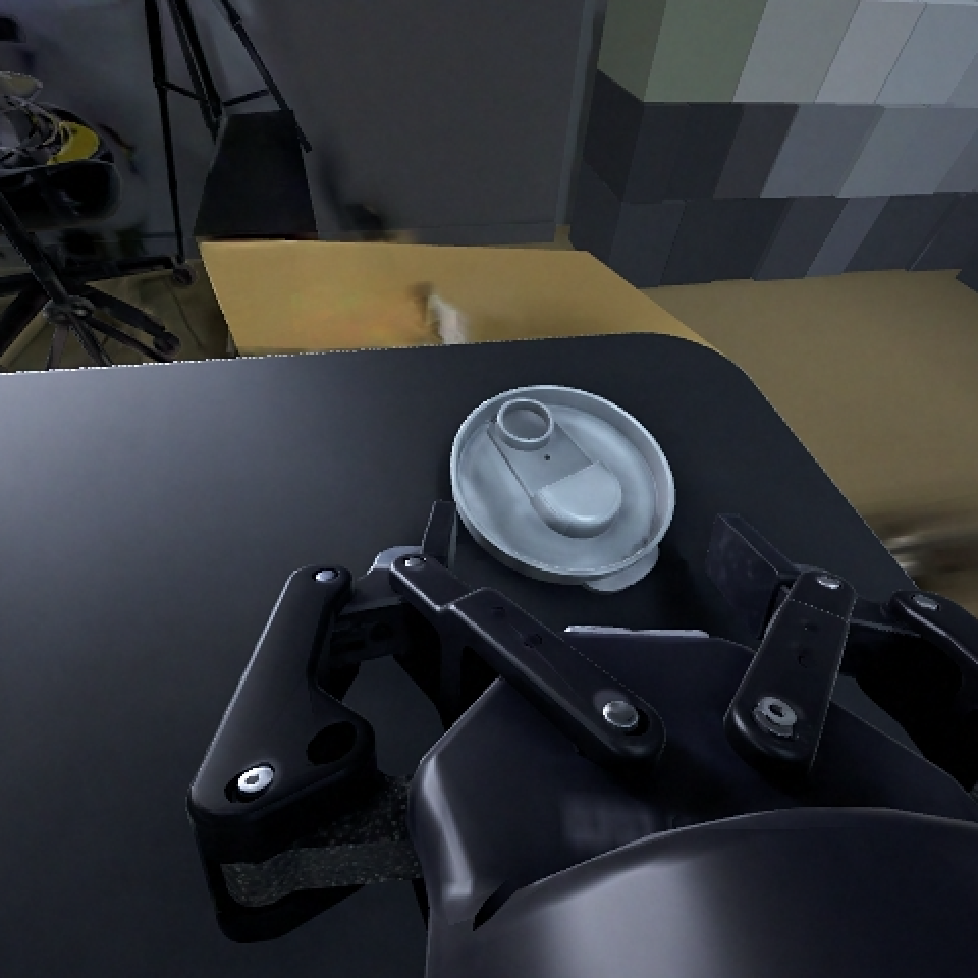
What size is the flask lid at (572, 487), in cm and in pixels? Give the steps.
Real size ≈ 8.6 cm
Edges: (450, 459), (672, 511)
Size in the image = √((672 − 450)² + (511 − 459)²) = 228 px
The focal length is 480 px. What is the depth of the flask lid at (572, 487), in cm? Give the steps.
Depth = focal length × real size / size in the image = 480 × 8.6 / 228 = 18.1 cm
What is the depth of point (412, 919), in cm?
11.4
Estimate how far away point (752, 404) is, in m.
0.239
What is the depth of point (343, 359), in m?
0.246
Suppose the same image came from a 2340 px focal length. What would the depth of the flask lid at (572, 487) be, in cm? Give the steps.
Depth = focal length × real size / size in the image = 2340 × 8.6 / 228 = 88.3 cm
